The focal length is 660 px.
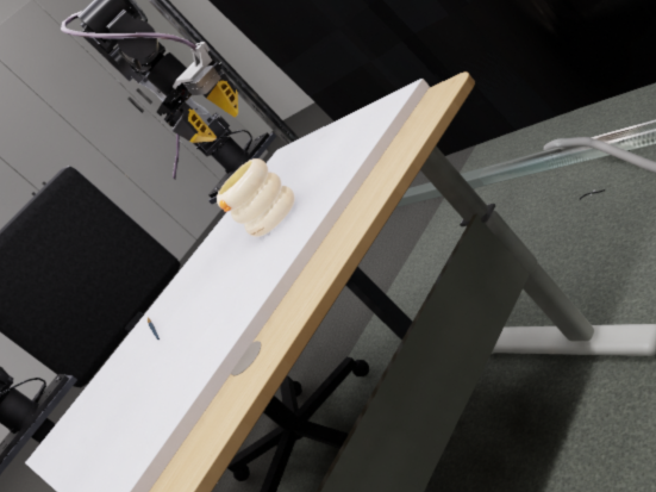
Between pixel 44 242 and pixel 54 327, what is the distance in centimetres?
21.7

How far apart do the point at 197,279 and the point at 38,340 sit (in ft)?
2.252

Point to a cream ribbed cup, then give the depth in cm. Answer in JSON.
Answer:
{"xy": [257, 195], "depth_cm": 104.5}

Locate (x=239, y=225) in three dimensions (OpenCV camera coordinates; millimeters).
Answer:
(-167, -38, 1244)

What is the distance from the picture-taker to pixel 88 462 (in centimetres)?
91.1

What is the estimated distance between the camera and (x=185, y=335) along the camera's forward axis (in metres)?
1.008

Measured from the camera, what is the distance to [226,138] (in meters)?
1.519

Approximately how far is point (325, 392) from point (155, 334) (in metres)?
0.733

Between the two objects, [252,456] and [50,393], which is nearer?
[50,393]

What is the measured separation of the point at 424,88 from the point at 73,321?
111.6 centimetres

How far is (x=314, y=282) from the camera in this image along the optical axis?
33.32 inches

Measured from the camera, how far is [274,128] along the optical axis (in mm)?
2505

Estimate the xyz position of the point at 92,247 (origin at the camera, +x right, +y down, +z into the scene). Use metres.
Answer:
(-0.625, 0.003, 1.740)

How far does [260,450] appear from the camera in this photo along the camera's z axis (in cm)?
177.0

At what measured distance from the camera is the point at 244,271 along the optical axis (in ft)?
3.360

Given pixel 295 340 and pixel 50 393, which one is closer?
pixel 295 340

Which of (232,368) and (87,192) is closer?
(232,368)

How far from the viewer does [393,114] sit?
1049 mm
